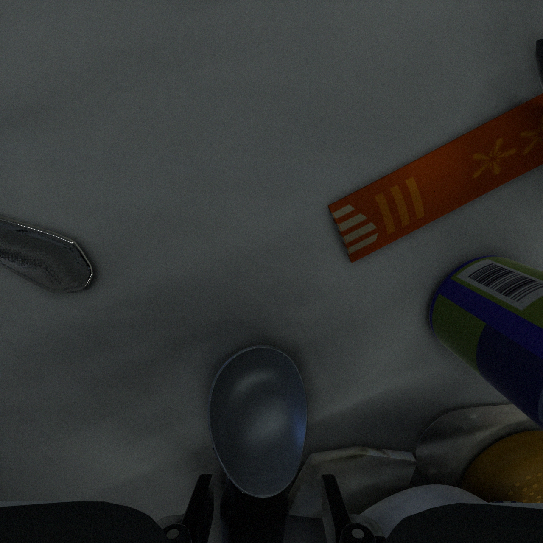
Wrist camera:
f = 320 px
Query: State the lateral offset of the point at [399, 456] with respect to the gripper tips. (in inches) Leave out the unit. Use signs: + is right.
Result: 3.0
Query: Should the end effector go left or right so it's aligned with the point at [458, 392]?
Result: right
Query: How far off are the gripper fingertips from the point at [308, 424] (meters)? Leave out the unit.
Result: 0.037
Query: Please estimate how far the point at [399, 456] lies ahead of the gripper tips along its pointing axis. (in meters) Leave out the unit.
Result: 0.022
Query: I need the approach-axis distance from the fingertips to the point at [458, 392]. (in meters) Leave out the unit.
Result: 0.017
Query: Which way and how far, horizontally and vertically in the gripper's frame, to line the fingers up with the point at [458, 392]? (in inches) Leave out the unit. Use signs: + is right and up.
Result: [4.3, 1.7]
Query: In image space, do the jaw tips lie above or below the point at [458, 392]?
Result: below
